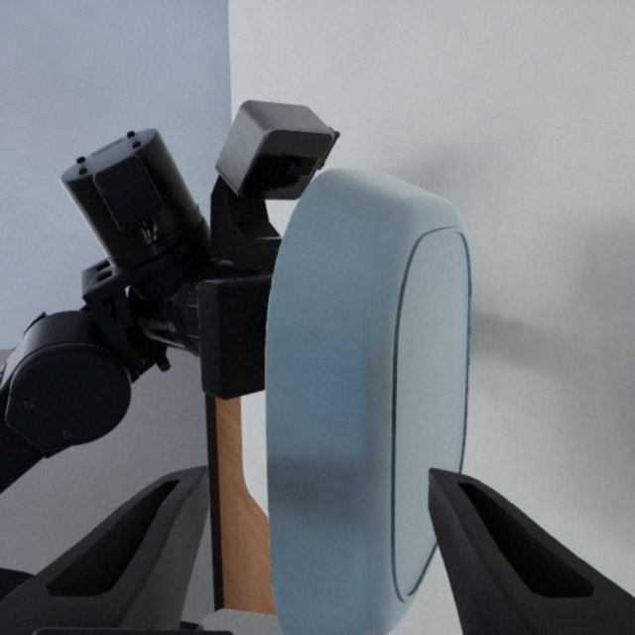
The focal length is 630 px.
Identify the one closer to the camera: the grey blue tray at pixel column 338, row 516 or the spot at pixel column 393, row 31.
The grey blue tray at pixel column 338, row 516
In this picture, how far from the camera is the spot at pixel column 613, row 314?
265 mm
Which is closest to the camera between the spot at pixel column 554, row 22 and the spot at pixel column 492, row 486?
The spot at pixel column 554, row 22
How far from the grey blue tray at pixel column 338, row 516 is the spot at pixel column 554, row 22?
247 mm
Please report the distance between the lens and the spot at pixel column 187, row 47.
711 mm
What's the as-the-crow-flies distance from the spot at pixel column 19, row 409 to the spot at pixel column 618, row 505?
289 mm
